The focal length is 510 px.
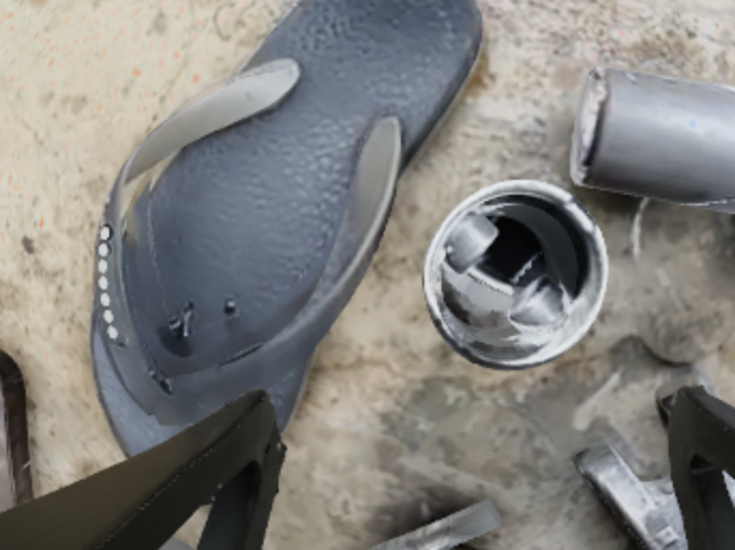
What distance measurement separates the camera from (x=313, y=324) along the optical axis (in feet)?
0.555

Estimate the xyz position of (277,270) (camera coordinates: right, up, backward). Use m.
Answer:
(-0.037, 0.001, -0.209)

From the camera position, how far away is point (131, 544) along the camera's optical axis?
0.170ft

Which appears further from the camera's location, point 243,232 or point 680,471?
point 243,232

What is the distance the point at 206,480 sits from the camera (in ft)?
0.233

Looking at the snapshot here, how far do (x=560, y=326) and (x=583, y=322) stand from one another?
12mm

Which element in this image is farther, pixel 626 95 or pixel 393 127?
pixel 393 127

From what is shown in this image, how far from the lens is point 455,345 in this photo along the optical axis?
0.489 feet

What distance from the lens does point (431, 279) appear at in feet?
0.487

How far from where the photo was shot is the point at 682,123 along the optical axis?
5.44 inches

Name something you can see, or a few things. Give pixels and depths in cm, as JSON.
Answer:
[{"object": "grey flip flop", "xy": [228, 260], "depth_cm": 21.2}]

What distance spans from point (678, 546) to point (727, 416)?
0.593ft

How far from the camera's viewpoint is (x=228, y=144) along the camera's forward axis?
20.8cm

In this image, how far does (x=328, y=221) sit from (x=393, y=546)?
149 mm

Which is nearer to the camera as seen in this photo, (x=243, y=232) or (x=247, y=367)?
(x=247, y=367)

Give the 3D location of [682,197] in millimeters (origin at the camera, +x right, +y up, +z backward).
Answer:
(112, 25, -157)

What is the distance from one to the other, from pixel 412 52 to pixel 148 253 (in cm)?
14.5

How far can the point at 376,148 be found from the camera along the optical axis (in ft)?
0.603
